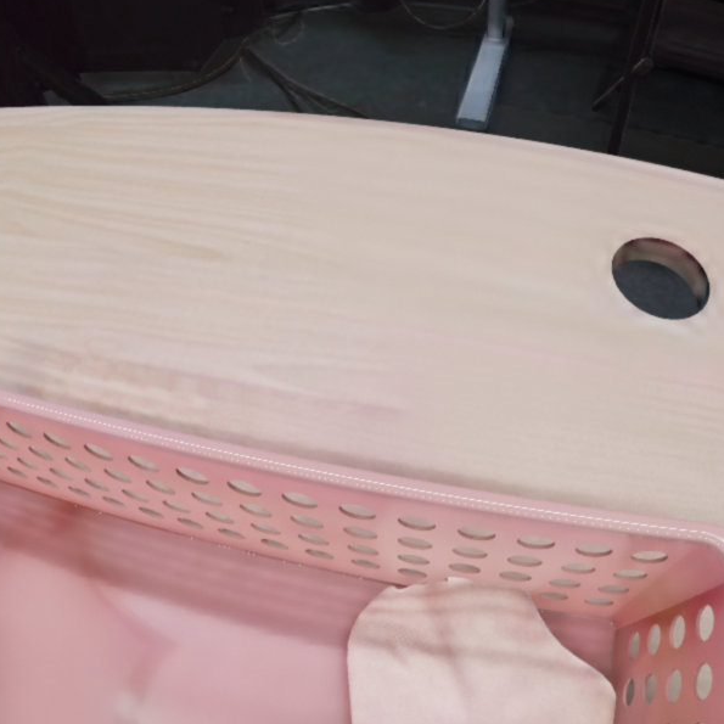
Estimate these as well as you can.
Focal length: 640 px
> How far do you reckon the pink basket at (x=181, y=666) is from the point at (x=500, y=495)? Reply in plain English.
The estimated distance from the point at (x=500, y=495) to the pink basket at (x=181, y=666) is 13.1 centimeters.
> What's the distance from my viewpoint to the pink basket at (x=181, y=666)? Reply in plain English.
The z-distance from the camera to the pink basket at (x=181, y=666) is 19.7 centimeters.
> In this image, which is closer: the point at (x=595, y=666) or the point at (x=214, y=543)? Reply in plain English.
Out of the point at (x=595, y=666) and the point at (x=214, y=543), closest to the camera is the point at (x=595, y=666).
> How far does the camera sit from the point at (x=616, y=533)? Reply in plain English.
From the look of it, the point at (x=616, y=533) is 13.7 centimeters from the camera.
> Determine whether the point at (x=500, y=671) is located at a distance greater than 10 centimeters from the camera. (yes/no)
Yes.
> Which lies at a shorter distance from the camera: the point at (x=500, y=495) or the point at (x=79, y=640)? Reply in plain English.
The point at (x=500, y=495) and the point at (x=79, y=640) differ in depth, and the closer of them is the point at (x=500, y=495).
